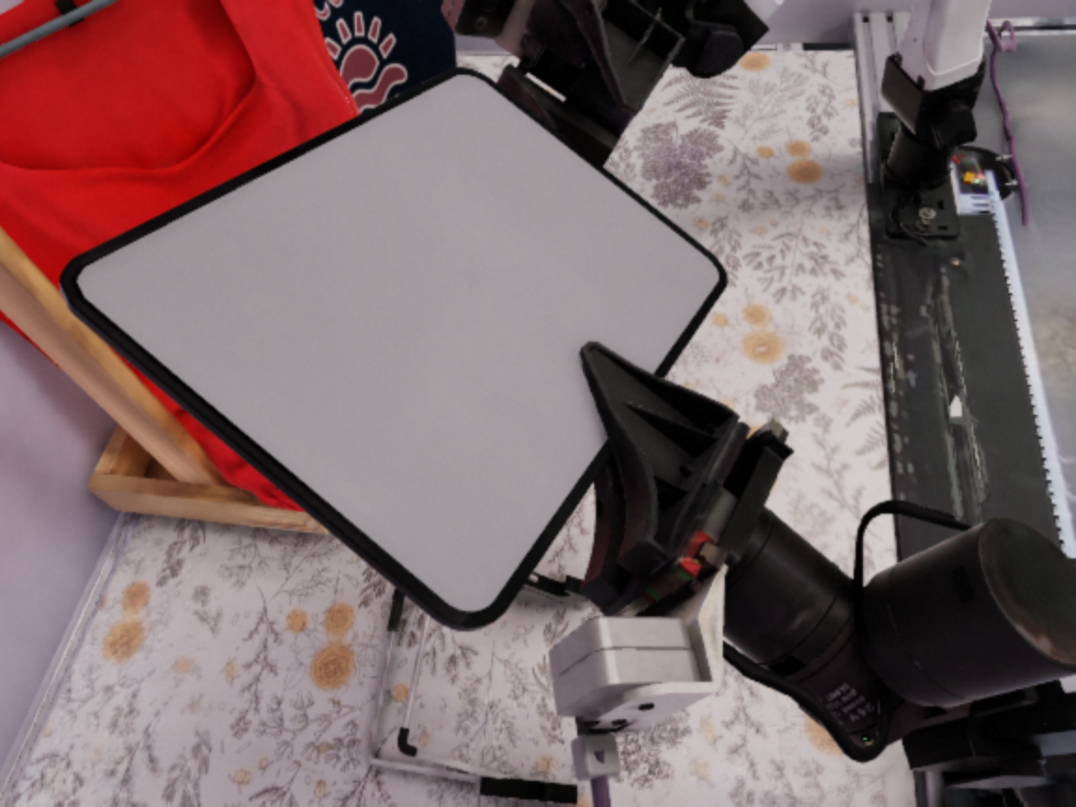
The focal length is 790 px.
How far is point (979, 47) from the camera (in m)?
0.724
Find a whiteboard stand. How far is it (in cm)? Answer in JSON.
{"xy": [542, 791], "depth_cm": 58.5}
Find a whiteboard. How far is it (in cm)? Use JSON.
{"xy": [346, 260], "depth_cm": 35.8}
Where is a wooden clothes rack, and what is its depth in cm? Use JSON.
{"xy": [142, 469], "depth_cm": 80.5}
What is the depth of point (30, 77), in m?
0.552
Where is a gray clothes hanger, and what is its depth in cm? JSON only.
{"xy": [30, 38], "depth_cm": 52.8}
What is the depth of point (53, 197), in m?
0.580
